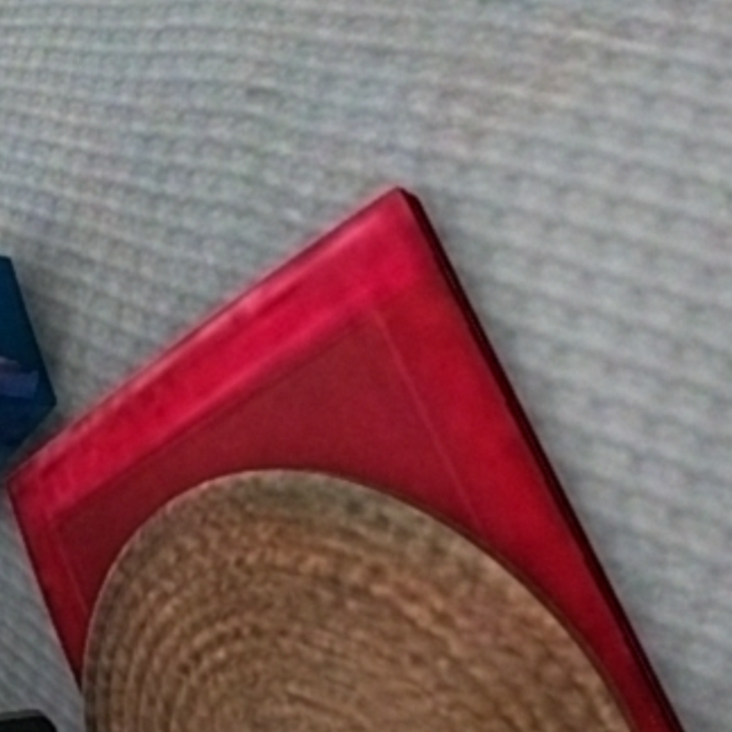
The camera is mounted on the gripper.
How far is it from the red booklet at (239, 395) over to the spot at pixel (78, 275)?
~3.1 inches
How far is it from the spot at pixel (418, 193) over to the spot at pixel (574, 490)?
~2.9 inches
How far is it from the spot at pixel (298, 359) over to the spot at pixel (393, 415)?
~1.1 inches
How far is it from the spot at pixel (214, 168) over to the spot at pixel (458, 171)?
~2.8 inches
hey which is further back, the spot at pixel (418, 193) or the spot at pixel (214, 168)
The spot at pixel (214, 168)
